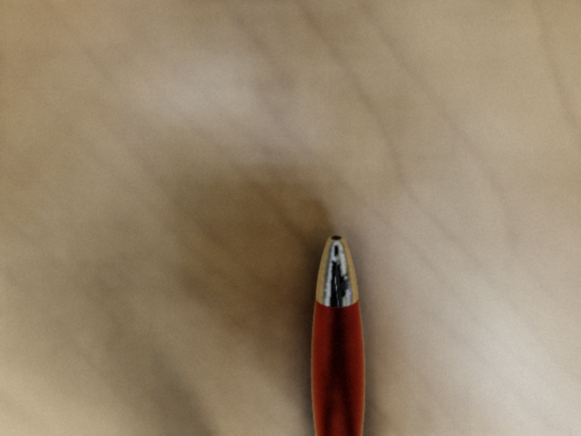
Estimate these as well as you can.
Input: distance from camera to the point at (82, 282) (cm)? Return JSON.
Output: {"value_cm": 13.8}
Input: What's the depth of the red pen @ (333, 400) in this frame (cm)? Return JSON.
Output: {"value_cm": 13.0}
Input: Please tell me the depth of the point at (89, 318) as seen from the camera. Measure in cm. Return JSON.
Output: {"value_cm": 14.1}
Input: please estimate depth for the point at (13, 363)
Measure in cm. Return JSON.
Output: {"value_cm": 14.6}
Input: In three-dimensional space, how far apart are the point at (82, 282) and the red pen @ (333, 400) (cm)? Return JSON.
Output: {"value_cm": 6.9}
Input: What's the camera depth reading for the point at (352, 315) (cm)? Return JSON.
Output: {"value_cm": 12.6}
